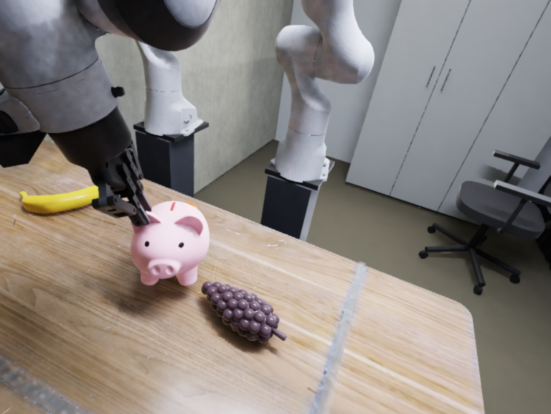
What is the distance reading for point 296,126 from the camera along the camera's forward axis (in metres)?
0.849

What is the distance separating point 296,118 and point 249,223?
319 millimetres

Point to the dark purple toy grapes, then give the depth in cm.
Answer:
(252, 323), 45.2 cm

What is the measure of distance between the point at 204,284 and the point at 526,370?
5.951 feet

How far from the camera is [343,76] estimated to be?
748 millimetres

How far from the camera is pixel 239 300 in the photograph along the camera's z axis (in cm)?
46.9

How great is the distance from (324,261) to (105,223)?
468 millimetres

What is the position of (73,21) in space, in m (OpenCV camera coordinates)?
(-0.178, -0.164, 0.275)

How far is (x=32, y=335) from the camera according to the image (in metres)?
0.441

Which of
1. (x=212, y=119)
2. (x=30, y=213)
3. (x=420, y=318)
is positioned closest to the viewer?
(x=420, y=318)

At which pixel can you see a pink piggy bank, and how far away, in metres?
(171,238), 0.451 metres

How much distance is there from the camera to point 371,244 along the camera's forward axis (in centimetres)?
217.6

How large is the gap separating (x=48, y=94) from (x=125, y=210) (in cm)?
14.7

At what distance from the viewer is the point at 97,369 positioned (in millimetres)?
416

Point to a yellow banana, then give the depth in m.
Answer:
(38, 203), 0.632 m

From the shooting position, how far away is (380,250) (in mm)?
2130

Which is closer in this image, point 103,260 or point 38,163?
point 103,260

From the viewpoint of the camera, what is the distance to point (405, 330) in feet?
1.782

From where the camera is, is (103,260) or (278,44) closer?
(103,260)

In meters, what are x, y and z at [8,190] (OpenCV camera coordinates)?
(-0.597, -0.036, 0.696)
